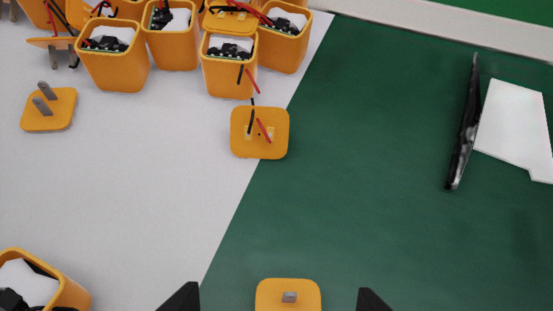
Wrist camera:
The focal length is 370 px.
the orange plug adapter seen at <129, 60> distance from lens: 0.222 m
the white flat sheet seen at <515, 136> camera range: 0.235 m
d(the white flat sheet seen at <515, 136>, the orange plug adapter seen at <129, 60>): 0.243 m
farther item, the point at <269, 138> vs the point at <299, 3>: the point at <299, 3>
